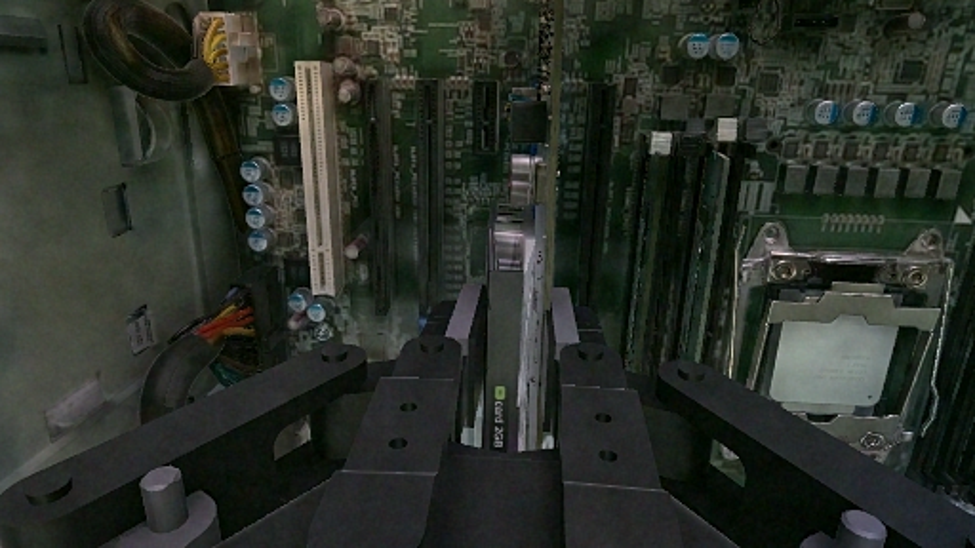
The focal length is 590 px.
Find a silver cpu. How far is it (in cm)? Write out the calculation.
Pixel: (844, 383)
Endpoints: (767, 353), (887, 374)
Size in the image = √((887 − 767)² + (374 − 353)²) = 122 px
Actual size ≈ 4.4 cm
Distance = focal length × actual size ÷ size in the image = 590 × 4.4 ÷ 122 = 21.3 cm
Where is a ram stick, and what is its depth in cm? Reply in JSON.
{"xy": [640, 265], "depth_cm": 20.4}
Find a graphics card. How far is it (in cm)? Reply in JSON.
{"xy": [513, 339], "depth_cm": 14.5}
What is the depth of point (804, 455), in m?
0.086
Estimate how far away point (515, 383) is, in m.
0.149
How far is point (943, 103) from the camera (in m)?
0.199
